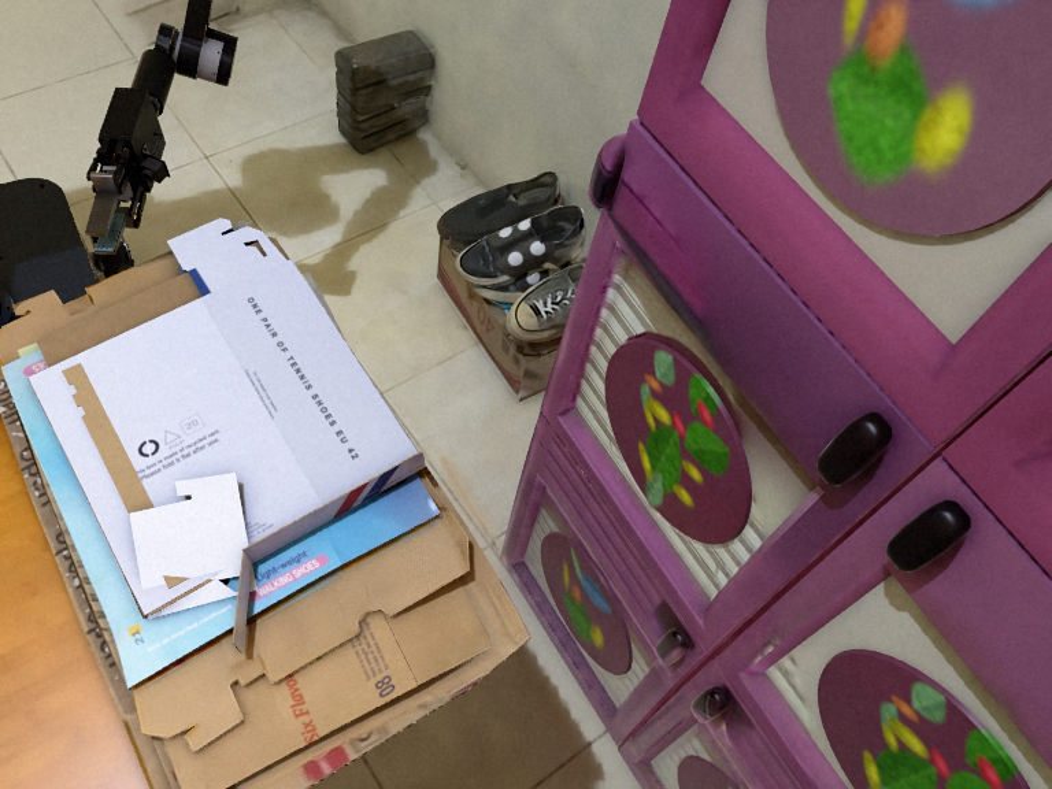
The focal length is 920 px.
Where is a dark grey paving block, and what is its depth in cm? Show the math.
Position in the image: (355, 63)
Edges: (338, 70), (429, 44)
Size in pixels = √((429 - 338)² + (70 - 44)²) = 95 px
True size ≈ 22.7 cm
Distance from the camera = focal length · true size / size in pixels = 920 · 22.7 / 95 = 219.8 cm
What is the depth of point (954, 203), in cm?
60.3
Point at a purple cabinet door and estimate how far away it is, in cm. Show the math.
Position in the image: (634, 621)
Edges: (516, 493), (667, 698)
Size in pixels = √((667 - 516)² + (698 - 493)²) = 255 px
True size ≈ 39.6 cm
Distance from the camera = focal length · true size / size in pixels = 920 · 39.6 / 255 = 142.9 cm
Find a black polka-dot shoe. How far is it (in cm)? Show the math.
Position in the image: (507, 258)
Edges: (463, 276), (586, 226)
Size in pixels = √((586 - 463)² + (276 - 226)²) = 133 px
True size ≈ 26.4 cm
Distance from the camera = focal length · true size / size in pixels = 920 · 26.4 / 133 = 182.6 cm
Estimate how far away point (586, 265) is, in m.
1.024
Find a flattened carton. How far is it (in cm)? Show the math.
Position in the image: (330, 702)
Edges: (172, 766), (473, 606)
Size in pixels = √((473 - 172)² + (766 - 606)²) = 341 px
True size ≈ 31.8 cm
Distance from the camera = focal length · true size / size in pixels = 920 · 31.8 / 341 = 85.8 cm
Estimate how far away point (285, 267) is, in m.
1.095
